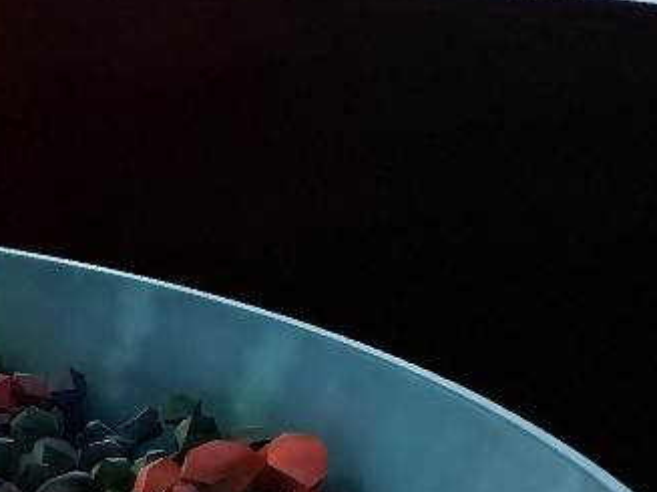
* **the spot at pixel <547, 159> depth:** 78.7 centimetres.
* **estimated depth of the spot at pixel <487, 59>:** 78.1 centimetres.
* **line length the spot at pixel <487, 59> to the spot at pixel <406, 213>:** 8.8 centimetres.
* **the spot at pixel <406, 213> distance from viewpoint:** 78.6 centimetres.
* **depth of the spot at pixel <77, 157>:** 77.5 centimetres.
